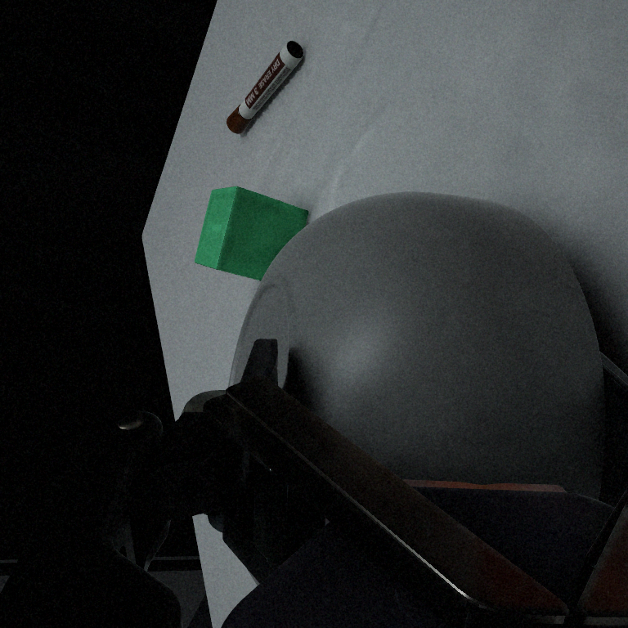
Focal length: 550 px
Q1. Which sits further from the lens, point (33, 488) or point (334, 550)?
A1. point (33, 488)

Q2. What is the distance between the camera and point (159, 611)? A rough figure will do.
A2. about 0.07 m

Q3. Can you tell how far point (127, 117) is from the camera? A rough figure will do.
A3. about 1.00 m

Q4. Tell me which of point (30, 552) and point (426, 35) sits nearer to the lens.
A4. point (30, 552)

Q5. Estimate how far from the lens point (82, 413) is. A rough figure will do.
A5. about 1.33 m

